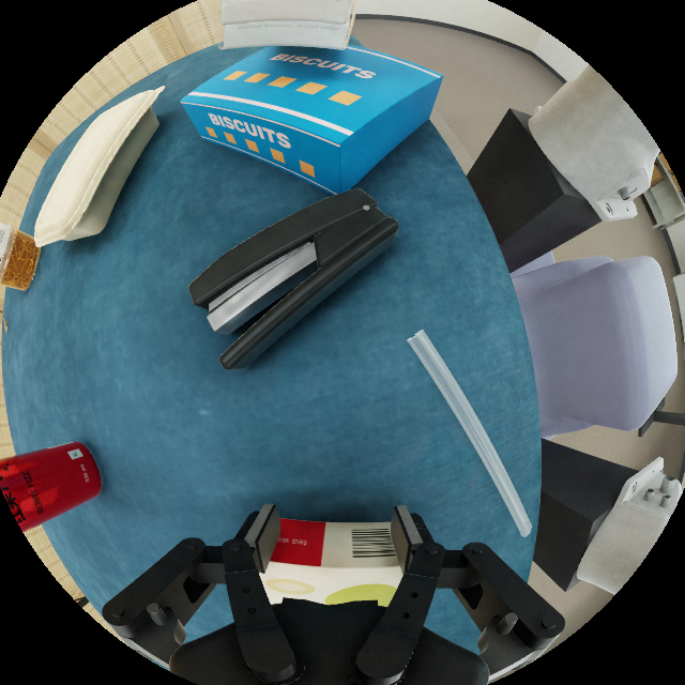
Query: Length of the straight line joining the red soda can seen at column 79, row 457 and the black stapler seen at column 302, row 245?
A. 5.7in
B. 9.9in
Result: B. 9.9in
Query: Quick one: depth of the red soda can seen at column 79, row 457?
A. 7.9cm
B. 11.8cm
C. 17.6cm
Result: B. 11.8cm
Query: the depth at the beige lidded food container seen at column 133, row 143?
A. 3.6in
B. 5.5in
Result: B. 5.5in
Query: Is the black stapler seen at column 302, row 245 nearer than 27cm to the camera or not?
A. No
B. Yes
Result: B. Yes
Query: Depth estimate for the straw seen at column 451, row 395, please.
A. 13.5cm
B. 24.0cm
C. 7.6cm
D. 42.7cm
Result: A. 13.5cm
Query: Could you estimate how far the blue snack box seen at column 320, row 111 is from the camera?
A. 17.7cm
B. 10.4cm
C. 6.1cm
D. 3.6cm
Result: B. 10.4cm
